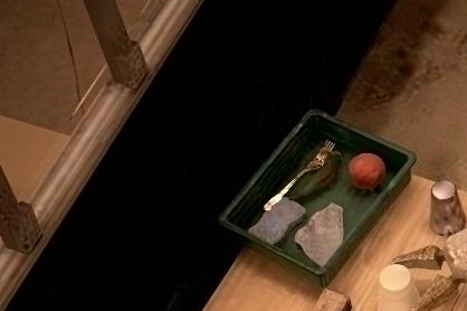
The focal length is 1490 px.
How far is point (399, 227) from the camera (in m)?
2.953
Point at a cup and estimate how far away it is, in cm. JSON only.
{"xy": [442, 195], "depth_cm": 285.8}
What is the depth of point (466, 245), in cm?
272.7
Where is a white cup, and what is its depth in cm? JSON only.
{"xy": [396, 310], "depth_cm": 277.2}
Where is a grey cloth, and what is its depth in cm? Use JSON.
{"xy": [320, 232], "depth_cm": 294.1}
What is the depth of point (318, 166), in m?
3.061
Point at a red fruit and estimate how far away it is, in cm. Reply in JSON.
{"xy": [361, 171], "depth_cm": 296.4}
